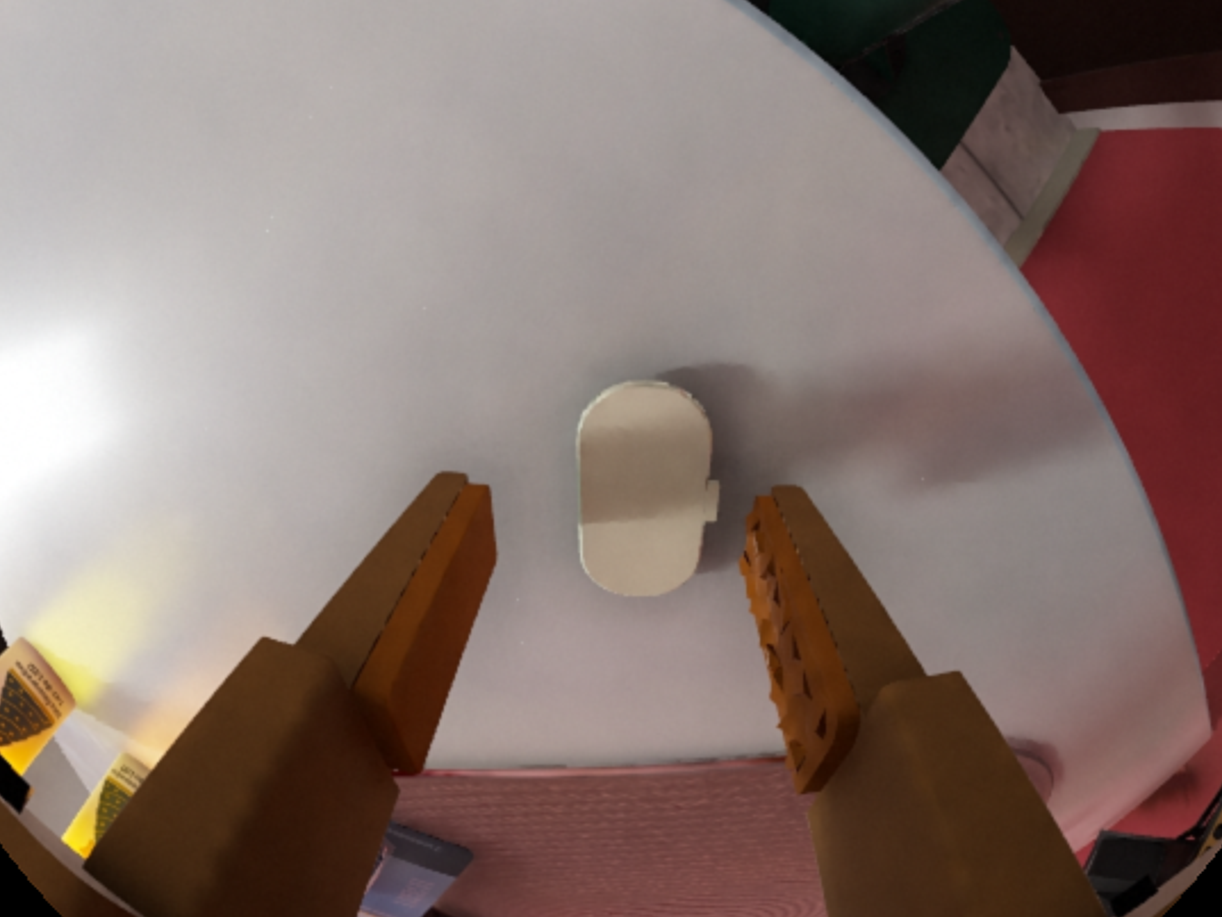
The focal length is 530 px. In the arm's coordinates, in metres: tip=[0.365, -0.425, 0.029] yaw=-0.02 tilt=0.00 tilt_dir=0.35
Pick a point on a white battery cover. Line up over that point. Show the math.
White battery cover: pixel (638, 488)
Spot straight below the gripper: (618, 503)
Error right in the picture ≈ 0.002 m
Error up in the picture ≈ 0.003 m
Picture right, in the arm's axes = (cos(yaw), sin(yaw)) = (cos(-0.02), sin(-0.02)) = (1.000, -0.020)
Picture up, in the arm's axes = (-sin(yaw), cos(yaw)) = (0.020, 1.000)
Move = error right × picture right + error up × picture up = 0.002 × (1.000, -0.020) + 0.003 × (0.020, 1.000) = (0.002, 0.003) m
Target = tip + move = (0.365, -0.425) + (0.002, 0.003) = (0.367, -0.422) m
Length of the move = √(0.002² + 0.003²) = 0.004 m
Already lined up (within 0.02 m)? 0.004 < 0.02, so yes
